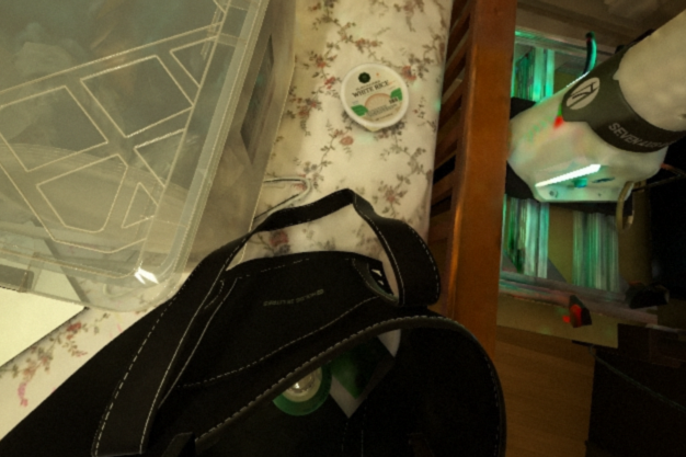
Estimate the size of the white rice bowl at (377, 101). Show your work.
True span ≈ 13.6 cm
Edges: (349, 70), (399, 120)
Span in the image = √((399 − 349)² + (120 − 70)²) = 71 px
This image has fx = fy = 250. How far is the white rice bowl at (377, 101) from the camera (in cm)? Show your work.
Depth = focal length × true span ÷ span in the image = 250 × 13.6 ÷ 71 = 47.9 cm
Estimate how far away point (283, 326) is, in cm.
26.7
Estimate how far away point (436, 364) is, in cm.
23.1
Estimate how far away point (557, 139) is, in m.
0.338
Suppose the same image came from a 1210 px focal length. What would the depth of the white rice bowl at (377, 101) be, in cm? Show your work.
Depth = focal length × true span ÷ span in the image = 1210 × 13.6 ÷ 71 = 231.8 cm
